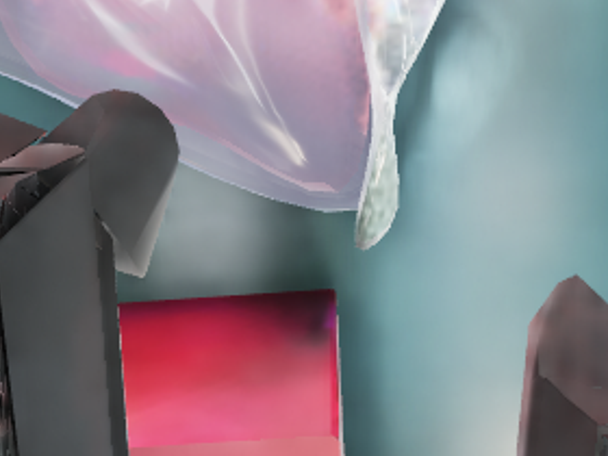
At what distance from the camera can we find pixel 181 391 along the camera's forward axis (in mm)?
150

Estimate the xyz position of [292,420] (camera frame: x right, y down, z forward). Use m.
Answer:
(-0.002, 0.028, 0.140)

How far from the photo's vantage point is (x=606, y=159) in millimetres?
171

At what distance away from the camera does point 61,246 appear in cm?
7.2

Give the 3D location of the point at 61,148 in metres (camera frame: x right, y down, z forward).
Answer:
(-0.019, -0.006, 0.076)

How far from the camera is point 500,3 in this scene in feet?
0.531

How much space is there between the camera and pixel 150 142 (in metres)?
0.081

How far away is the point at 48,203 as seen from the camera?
70 mm

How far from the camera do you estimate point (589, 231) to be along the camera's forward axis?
0.176 m

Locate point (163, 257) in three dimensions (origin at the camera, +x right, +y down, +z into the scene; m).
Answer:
(-0.026, 0.005, 0.180)

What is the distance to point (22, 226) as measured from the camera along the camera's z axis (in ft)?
0.217

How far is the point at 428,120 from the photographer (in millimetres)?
169
